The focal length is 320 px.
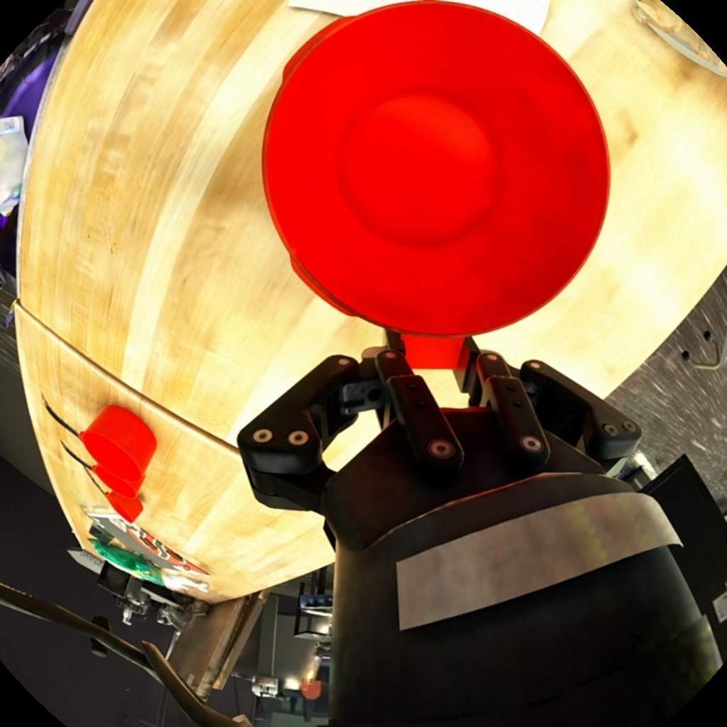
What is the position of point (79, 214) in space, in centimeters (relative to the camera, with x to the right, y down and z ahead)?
(-23.4, -12.3, 17.3)

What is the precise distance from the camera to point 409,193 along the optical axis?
168 mm

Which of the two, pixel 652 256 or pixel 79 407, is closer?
pixel 652 256

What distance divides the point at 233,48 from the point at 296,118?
0.354ft

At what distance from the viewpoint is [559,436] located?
0.110 meters

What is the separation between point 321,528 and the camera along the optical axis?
414mm

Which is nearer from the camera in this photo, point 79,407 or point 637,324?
point 637,324

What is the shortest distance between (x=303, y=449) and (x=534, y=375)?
92mm

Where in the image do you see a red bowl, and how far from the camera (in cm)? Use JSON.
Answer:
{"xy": [439, 169], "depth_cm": 15.9}

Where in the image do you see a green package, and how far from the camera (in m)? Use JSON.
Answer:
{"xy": [140, 566], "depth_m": 0.599}

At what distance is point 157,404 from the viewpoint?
295 mm

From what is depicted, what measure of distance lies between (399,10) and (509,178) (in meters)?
0.115

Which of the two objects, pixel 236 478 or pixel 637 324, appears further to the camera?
pixel 236 478

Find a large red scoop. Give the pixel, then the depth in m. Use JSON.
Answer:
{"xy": [113, 452], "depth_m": 0.314}

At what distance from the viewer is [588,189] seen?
0.104 meters

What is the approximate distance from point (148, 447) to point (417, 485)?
0.347 m

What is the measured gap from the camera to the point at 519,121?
0.118 m

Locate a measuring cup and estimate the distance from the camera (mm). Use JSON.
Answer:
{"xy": [134, 508], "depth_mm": 385}

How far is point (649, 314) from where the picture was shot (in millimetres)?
210

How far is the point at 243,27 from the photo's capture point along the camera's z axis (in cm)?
11.0

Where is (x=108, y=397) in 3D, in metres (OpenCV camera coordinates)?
(-0.290, 0.039, 0.288)
